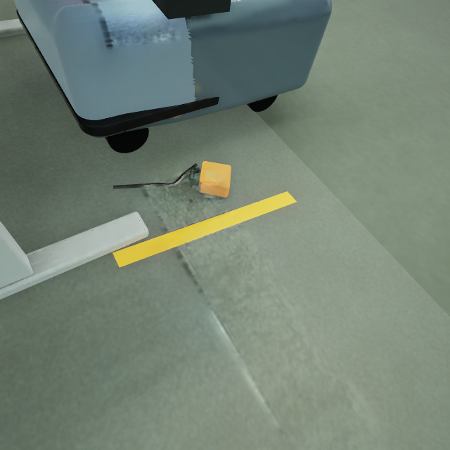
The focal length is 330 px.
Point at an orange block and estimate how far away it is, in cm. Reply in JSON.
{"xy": [218, 176], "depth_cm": 90.8}
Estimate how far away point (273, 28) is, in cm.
81.9
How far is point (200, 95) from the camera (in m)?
0.864
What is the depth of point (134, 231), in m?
0.794
